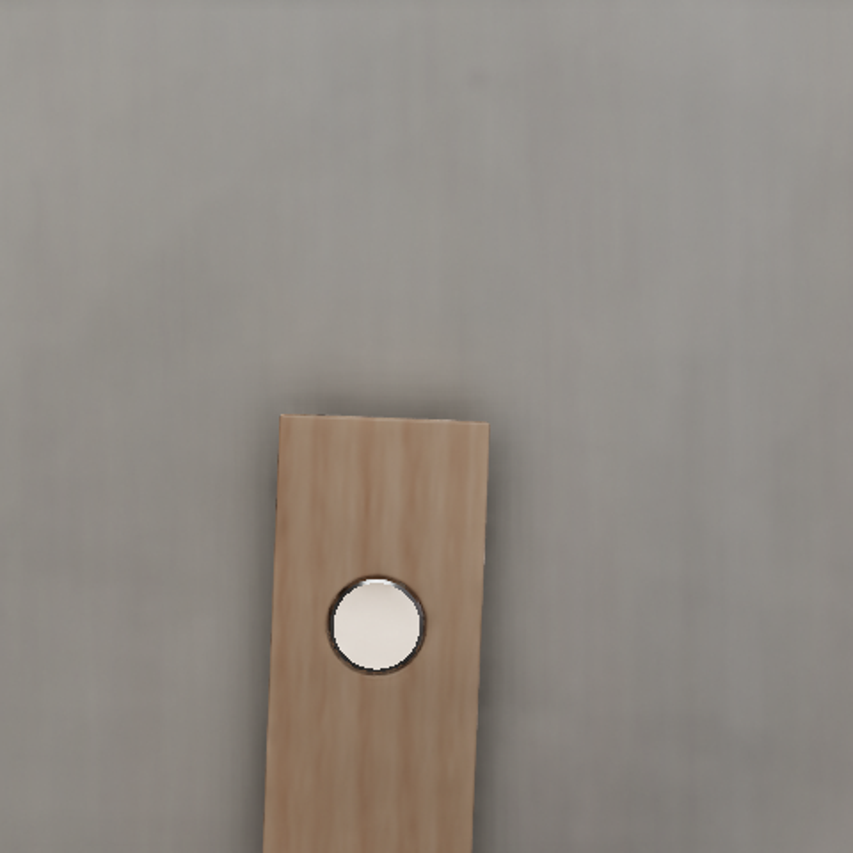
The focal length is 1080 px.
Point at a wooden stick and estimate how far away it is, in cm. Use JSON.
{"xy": [352, 557], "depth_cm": 9.0}
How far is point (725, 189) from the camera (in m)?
0.096
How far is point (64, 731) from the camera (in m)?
0.097
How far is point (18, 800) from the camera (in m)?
0.097
